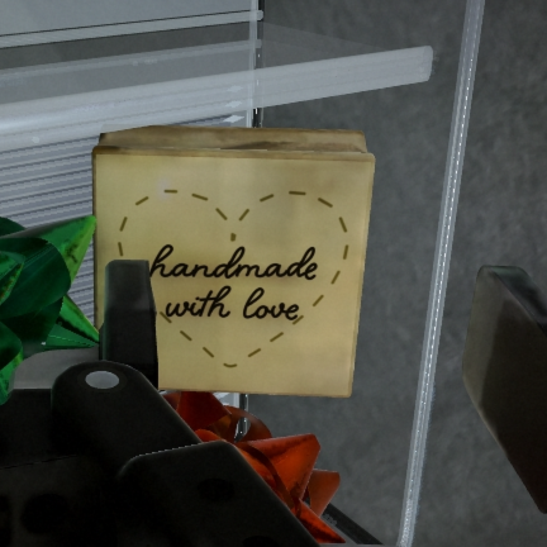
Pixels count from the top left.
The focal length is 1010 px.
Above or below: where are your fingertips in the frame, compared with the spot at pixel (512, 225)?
The fingertips appear below the spot at pixel (512, 225) in the frame.

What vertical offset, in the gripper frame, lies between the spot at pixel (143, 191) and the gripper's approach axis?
Looks like 1.2 cm up.

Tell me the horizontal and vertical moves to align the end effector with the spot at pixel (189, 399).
Jog 1.8 cm to the left and 3.7 cm down.

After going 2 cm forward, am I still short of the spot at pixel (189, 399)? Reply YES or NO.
YES

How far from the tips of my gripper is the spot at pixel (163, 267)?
Looks like 3.4 cm.

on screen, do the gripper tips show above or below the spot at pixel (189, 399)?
The gripper tips appear above the spot at pixel (189, 399) in the photo.

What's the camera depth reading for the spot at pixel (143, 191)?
18.7 cm from the camera.

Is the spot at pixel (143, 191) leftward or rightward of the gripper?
Left, no doubt.

